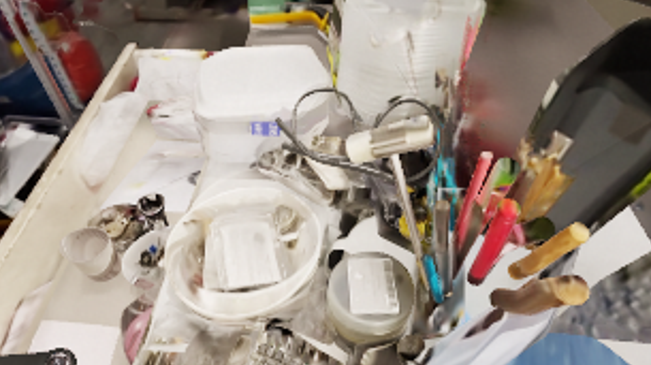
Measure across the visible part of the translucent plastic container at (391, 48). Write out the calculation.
Physical size ≈ 13.2 cm
Opposite edges: (328, 36), (465, 63)
Apparent size = √((465 - 328)² + (63 - 36)²) = 140 px
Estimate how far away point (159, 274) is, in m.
0.534
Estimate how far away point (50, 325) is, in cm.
49.3
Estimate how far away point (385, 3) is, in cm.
35.1
